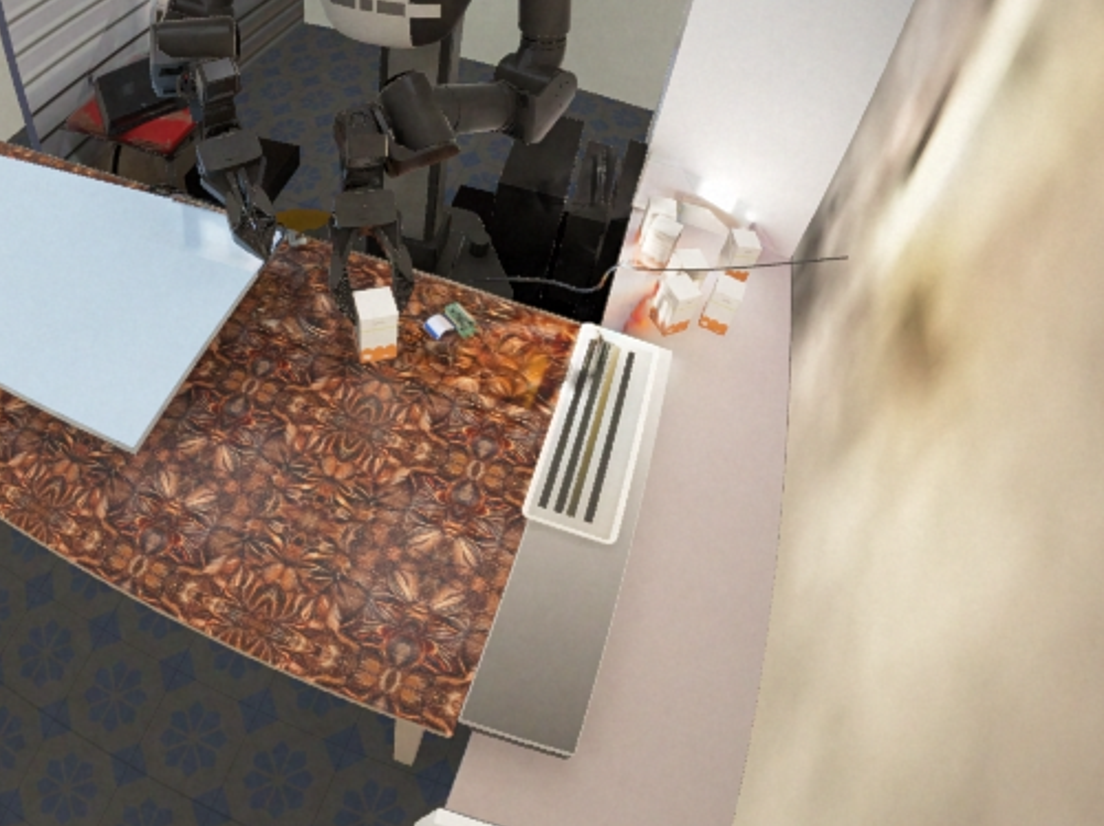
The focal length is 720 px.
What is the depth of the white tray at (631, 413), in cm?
100.3
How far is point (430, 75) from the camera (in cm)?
138.2
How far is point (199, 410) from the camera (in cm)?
92.0
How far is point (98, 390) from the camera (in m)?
0.821
